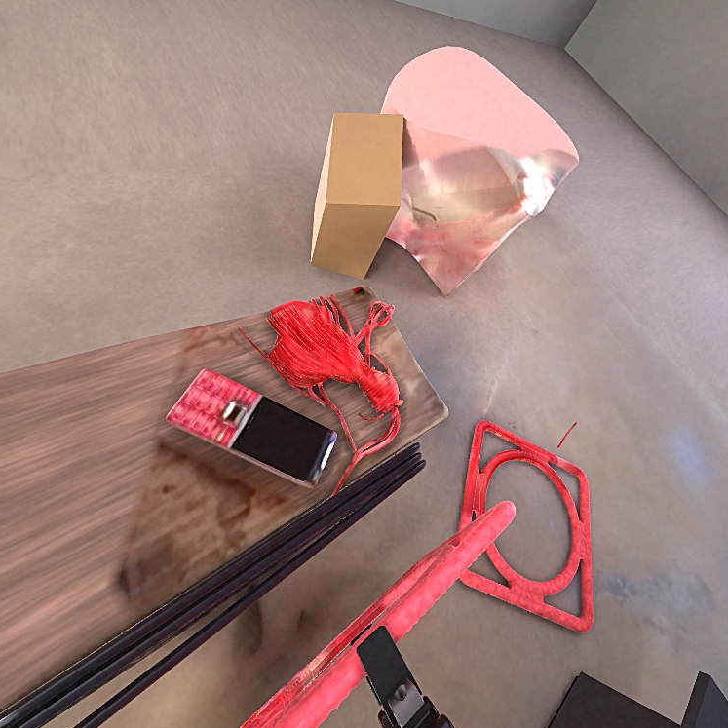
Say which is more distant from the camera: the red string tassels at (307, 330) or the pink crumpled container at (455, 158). the pink crumpled container
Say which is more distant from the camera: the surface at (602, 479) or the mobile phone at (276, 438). the surface at (602, 479)
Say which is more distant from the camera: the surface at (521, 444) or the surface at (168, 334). the surface at (521, 444)
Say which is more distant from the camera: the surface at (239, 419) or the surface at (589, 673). the surface at (589, 673)
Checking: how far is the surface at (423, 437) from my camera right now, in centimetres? 63.3 centimetres
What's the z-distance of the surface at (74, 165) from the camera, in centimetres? 61.8 centimetres
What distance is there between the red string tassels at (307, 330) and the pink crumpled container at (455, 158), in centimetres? 59.5 centimetres
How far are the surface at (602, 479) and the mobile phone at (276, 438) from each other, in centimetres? 89.8 centimetres
